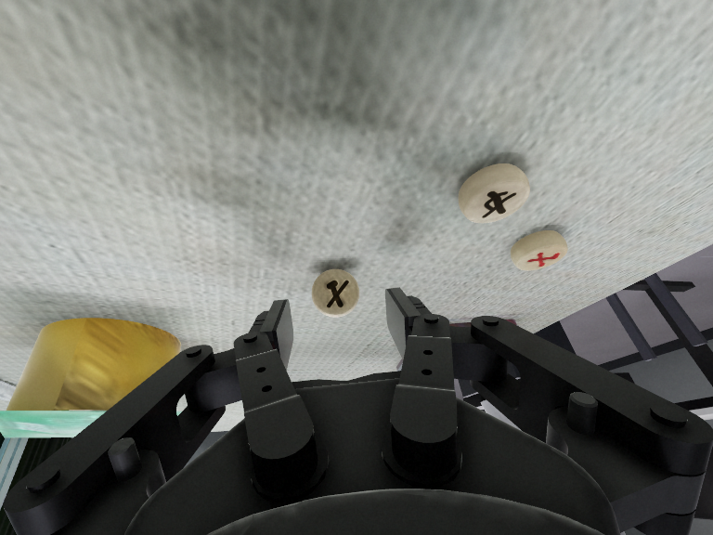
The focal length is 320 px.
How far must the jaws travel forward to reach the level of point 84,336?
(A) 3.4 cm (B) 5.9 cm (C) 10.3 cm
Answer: A
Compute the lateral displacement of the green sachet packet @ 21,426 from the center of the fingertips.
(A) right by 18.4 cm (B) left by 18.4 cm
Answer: B
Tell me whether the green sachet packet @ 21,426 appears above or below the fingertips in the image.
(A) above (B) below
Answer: B
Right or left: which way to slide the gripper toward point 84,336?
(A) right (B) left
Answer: B
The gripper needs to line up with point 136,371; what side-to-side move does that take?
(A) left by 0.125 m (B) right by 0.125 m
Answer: A
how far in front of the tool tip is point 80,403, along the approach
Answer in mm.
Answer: 8 mm.
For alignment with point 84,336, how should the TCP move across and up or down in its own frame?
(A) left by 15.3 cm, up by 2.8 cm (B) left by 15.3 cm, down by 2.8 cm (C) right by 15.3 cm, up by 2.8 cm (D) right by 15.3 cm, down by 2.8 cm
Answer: B
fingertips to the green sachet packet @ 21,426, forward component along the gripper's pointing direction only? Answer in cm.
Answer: 1.5 cm.
